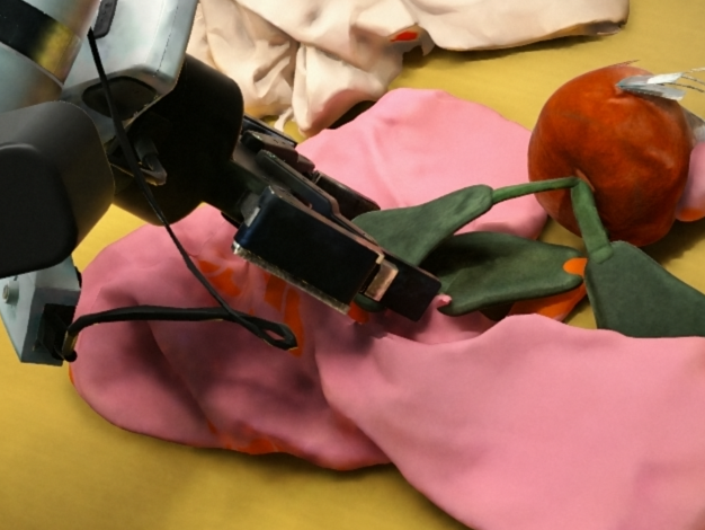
Looking through the camera, pixel (607,2) is about 1.60 metres away.
The distance between the lens and the red-orange plush near (610,152) is 1.47 metres.
Pixel (125,512) sits 1.51 metres from the camera.
Out of pixel (320,429) and pixel (10,63), the one further from the camera is pixel (320,429).
